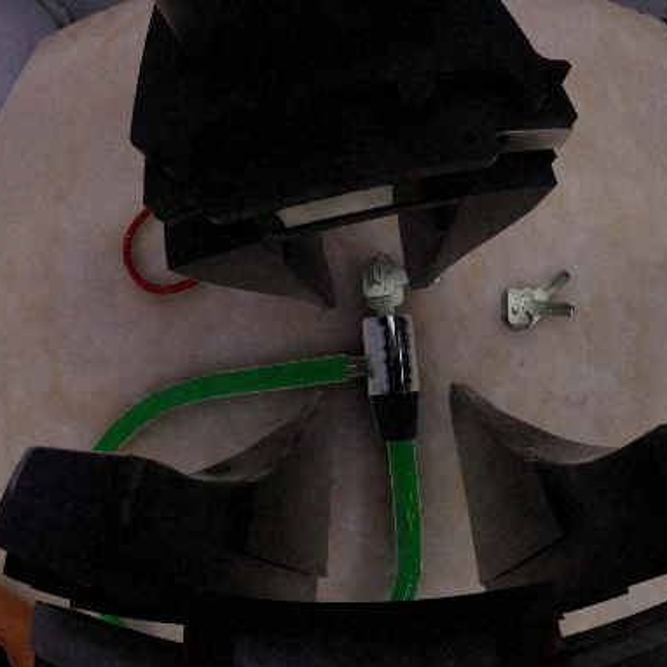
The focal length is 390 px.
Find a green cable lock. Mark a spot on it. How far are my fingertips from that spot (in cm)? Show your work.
Where the fingertips would meet: at (389, 385), depth ≈ 14.0 cm
Green cable lock: at (381, 343), depth ≈ 16.4 cm
Forward = object depth − fingertip depth = 16.4 − 14.0 = 2.4 cm
Right of the fingertips ≈ -0.2 cm
Down from the fingertips ≈ -1.5 cm
Distance = √(forward² + right² + down²) = √(2.4² + (-0.2)² + (-1.5)²) = 2.8 cm
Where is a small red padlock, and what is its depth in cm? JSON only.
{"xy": [187, 281], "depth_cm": 19.0}
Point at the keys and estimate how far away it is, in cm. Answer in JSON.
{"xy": [535, 304], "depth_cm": 18.2}
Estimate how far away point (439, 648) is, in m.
0.02
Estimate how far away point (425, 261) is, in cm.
11.0
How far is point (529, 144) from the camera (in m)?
0.06
